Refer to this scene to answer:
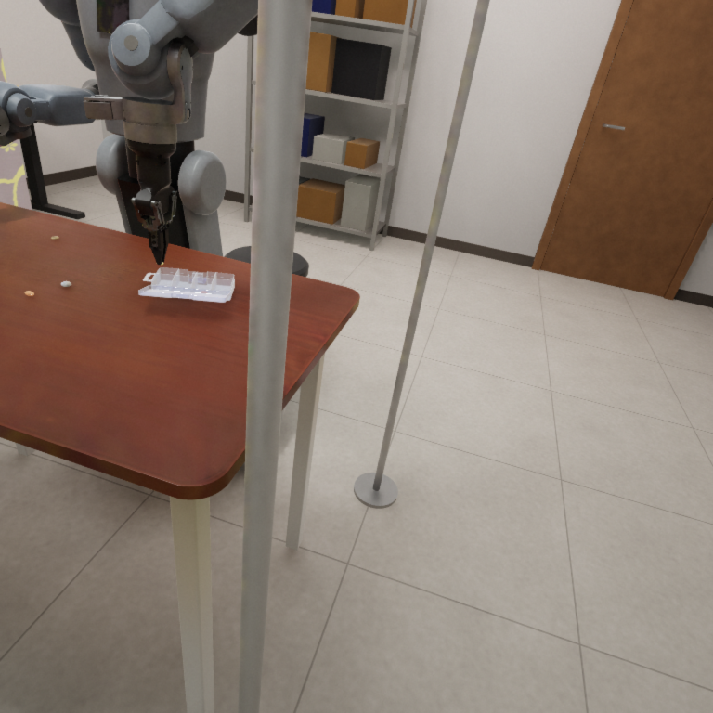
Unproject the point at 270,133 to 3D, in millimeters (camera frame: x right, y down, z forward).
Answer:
(-38, -99, 218)

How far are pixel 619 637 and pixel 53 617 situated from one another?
1347 millimetres

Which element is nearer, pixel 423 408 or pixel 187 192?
pixel 187 192

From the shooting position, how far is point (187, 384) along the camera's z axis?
652mm

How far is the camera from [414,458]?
5.569 ft

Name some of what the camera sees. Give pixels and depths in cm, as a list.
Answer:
- clear plastic compartment box (168, 285): 85.5 cm

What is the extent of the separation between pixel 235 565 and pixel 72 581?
1.226ft

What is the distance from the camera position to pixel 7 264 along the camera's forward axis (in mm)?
886

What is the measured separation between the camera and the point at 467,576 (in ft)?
4.327

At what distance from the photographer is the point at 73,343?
2.289 ft

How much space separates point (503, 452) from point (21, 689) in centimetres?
148.6

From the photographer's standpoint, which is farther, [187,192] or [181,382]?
[187,192]

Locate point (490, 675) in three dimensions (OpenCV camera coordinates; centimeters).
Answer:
(30.4, 72.2, 110.7)

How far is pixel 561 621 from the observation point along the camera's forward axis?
1245 millimetres

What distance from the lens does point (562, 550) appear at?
1.442m

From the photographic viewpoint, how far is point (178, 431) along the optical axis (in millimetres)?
573

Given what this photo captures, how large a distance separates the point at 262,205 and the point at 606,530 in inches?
65.30

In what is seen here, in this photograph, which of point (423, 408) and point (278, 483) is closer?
point (278, 483)
